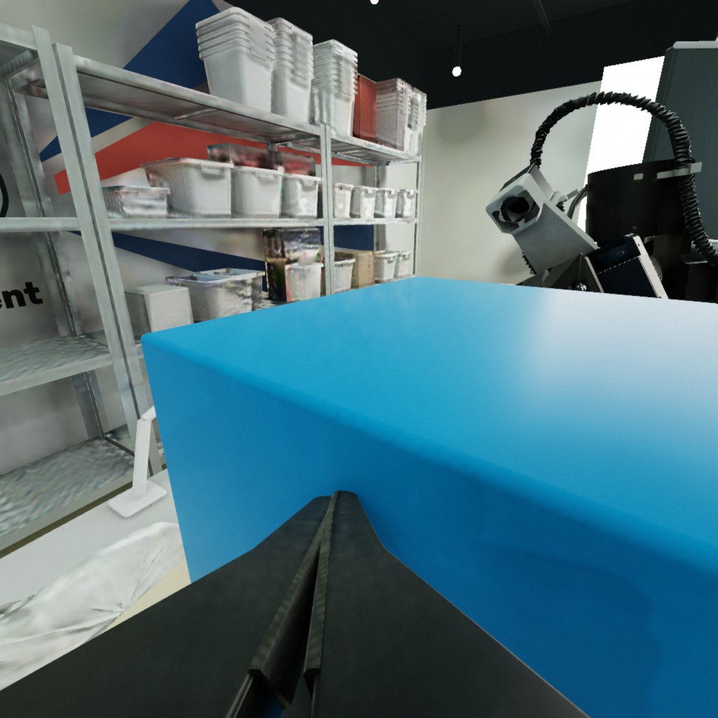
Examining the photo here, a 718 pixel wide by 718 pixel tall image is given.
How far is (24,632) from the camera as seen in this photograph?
37.2cm

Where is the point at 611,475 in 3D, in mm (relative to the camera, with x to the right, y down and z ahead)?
(41, 19, 62)

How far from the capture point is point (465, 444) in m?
0.07

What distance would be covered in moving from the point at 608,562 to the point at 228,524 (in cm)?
11.9

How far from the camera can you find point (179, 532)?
0.56m

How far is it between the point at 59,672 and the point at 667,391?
0.12m

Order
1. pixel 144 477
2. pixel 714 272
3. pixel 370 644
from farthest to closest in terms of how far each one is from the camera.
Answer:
pixel 144 477 > pixel 714 272 > pixel 370 644

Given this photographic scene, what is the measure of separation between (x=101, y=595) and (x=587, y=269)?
58.2 cm

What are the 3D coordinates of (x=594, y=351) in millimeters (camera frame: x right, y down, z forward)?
(73, -2, 120)

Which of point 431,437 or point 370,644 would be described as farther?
point 431,437

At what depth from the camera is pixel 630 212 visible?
31.7 centimetres

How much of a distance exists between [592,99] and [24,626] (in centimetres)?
70.6

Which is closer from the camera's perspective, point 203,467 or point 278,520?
point 278,520

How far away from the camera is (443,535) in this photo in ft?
0.24

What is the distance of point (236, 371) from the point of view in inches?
4.24

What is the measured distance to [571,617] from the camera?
6.0 cm

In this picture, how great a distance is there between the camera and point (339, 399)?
3.51 inches
